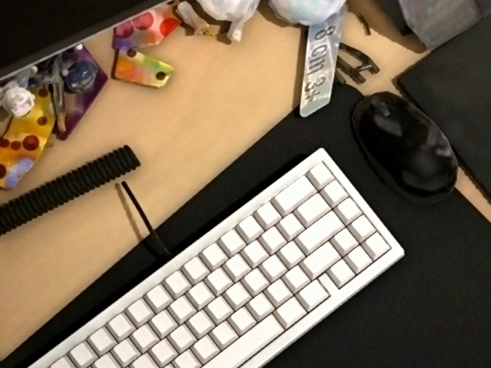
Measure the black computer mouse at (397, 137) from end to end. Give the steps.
True size ≈ 11.4 cm
Edge pixels: (366, 97), (445, 197)
Size in the image = √((445 − 366)² + (197 − 97)²) = 127 px
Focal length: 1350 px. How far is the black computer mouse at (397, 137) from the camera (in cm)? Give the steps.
Distance from the camera = focal length × true size ÷ size in the image = 1350 × 11.4 ÷ 127 = 121.2 cm
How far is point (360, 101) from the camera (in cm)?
121.5
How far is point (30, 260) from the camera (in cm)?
116.3
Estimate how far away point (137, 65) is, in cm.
121.2
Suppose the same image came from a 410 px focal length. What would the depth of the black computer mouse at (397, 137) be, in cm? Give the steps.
Distance from the camera = focal length × true size ÷ size in the image = 410 × 11.4 ÷ 127 = 36.8 cm
